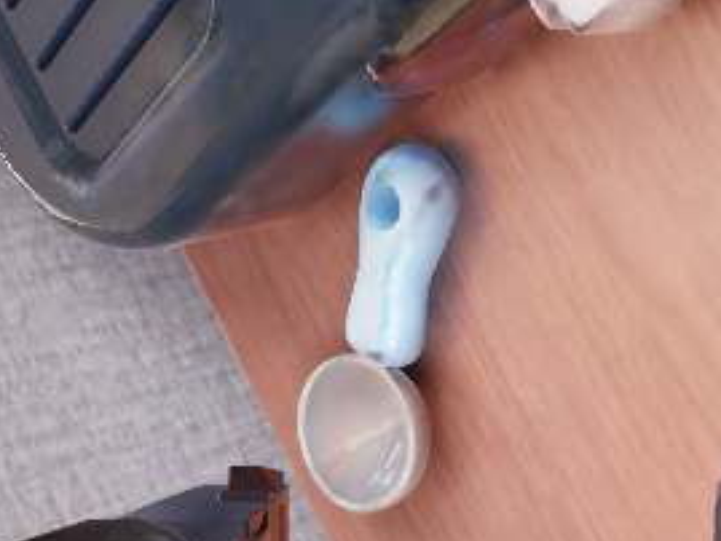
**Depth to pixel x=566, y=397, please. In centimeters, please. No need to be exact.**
Pixel x=566, y=397 is at a depth of 28 centimeters.

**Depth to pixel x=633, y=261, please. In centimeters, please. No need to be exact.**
Looking through the camera, pixel x=633, y=261 is about 27 centimeters away.

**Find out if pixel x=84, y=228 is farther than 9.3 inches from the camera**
Yes.

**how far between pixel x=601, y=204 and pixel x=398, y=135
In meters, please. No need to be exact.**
Taking depth into account, pixel x=601, y=204 and pixel x=398, y=135 are 0.05 meters apart.

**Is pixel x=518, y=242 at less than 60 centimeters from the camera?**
Yes.

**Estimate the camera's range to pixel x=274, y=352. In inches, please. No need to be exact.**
The camera sees pixel x=274, y=352 at a depth of 14 inches.

